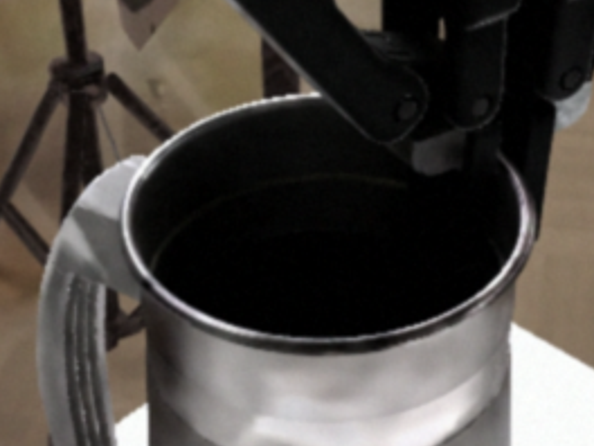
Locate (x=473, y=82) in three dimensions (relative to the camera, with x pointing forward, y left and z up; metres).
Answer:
(0.258, -0.033, 0.027)

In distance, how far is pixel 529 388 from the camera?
650 millimetres

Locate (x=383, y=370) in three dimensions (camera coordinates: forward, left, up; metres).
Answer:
(0.251, -0.016, -0.027)

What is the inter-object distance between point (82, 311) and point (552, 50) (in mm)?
145

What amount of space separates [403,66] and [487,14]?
0.018 m

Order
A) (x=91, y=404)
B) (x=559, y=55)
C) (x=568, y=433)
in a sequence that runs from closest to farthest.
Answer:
(x=559, y=55) → (x=91, y=404) → (x=568, y=433)

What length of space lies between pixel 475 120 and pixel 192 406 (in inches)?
3.14

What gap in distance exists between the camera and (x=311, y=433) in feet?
0.853

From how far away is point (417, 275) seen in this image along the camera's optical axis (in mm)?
330

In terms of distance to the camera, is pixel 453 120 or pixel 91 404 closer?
pixel 453 120

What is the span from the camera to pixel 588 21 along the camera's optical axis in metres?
0.265

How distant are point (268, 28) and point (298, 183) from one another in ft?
0.315

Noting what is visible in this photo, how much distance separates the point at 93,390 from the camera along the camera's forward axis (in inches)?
14.78

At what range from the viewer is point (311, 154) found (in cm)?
31.4

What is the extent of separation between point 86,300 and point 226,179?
2.33 inches

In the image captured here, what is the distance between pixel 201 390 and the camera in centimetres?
26.4

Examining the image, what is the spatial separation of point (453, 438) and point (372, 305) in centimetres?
7.5

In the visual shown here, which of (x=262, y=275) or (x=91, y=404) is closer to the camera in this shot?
(x=262, y=275)

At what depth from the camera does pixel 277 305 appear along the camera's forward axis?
34.4 cm

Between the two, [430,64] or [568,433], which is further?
[568,433]

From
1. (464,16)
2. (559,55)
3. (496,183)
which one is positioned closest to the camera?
(464,16)

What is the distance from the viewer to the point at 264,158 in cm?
31.2

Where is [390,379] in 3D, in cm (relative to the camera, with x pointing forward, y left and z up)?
(25.3, -1.7, -2.9)
